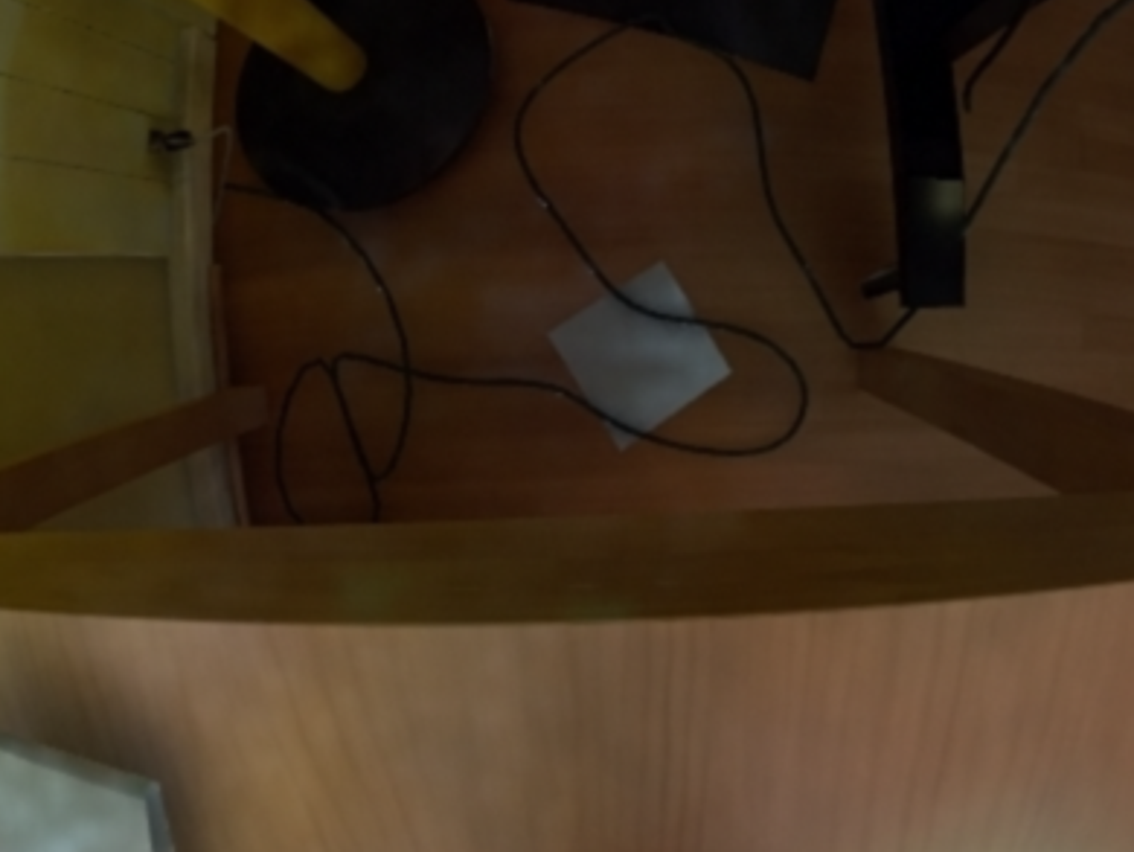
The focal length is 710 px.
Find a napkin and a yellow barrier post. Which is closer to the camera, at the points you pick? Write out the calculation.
Napkin: pixel (629, 385), depth ~ 85.5 cm
Yellow barrier post: pixel (373, 135), depth ~ 70.0 cm
Compare the depths: 70.0 < 85.5
Answer: yellow barrier post
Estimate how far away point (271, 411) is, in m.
0.841
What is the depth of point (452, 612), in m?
0.128
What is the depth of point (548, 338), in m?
0.837
